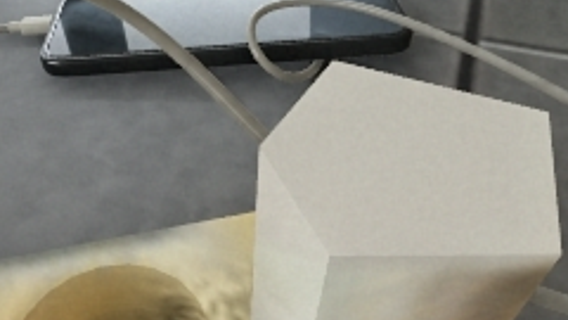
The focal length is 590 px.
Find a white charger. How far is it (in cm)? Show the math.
Pixel: (384, 195)
Opposite edges: (256, 236), (560, 250)
Size in pixels = √((560 - 256)² + (250 - 236)²) = 304 px
Physical size ≈ 3.9 cm
Depth = focal length × physical size / size in pixels = 590 × 3.9 / 304 = 7.6 cm
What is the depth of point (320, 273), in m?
0.068
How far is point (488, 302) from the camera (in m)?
0.071
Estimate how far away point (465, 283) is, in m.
0.067
